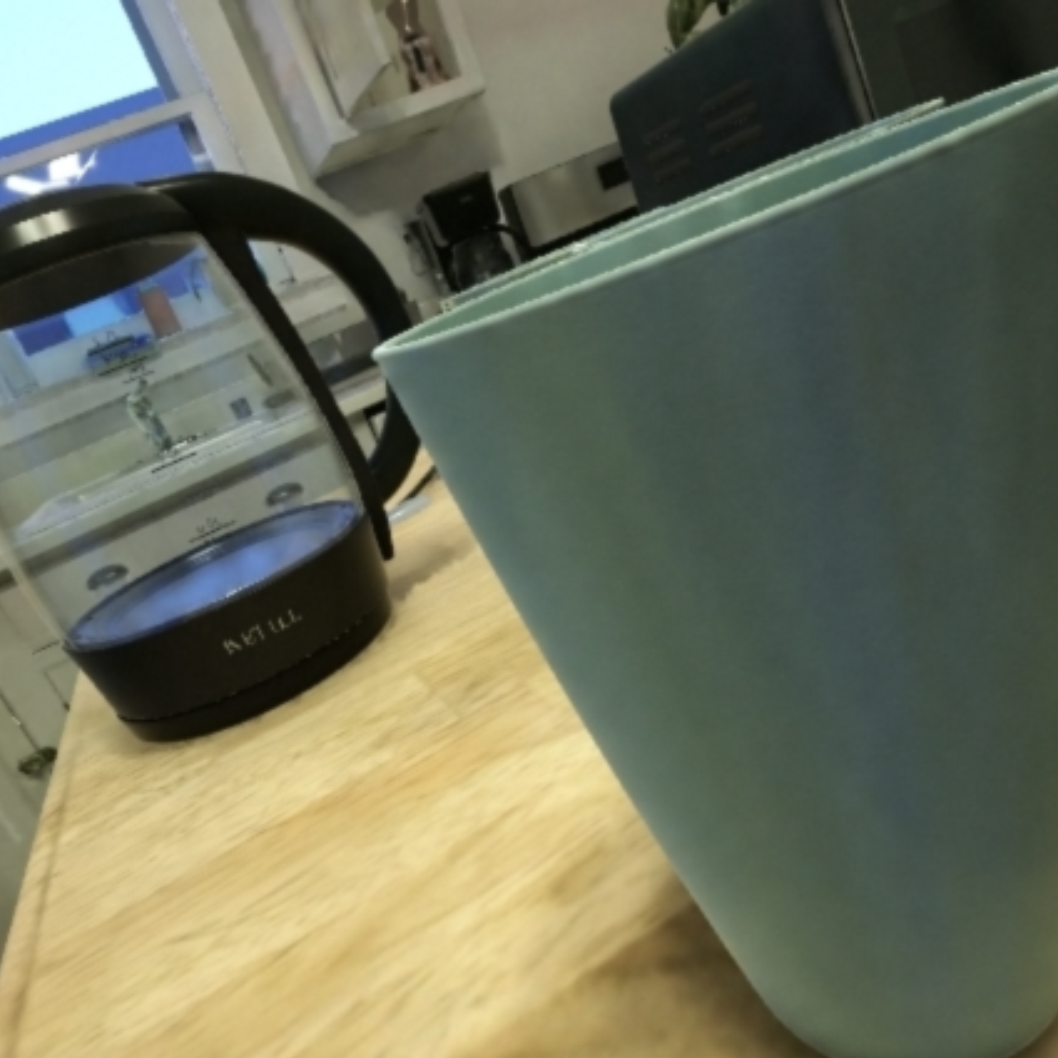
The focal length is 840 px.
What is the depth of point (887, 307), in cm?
7.2
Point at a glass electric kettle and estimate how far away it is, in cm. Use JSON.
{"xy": [158, 414], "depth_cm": 32.0}
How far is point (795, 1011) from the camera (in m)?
0.132
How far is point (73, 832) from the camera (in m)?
0.333
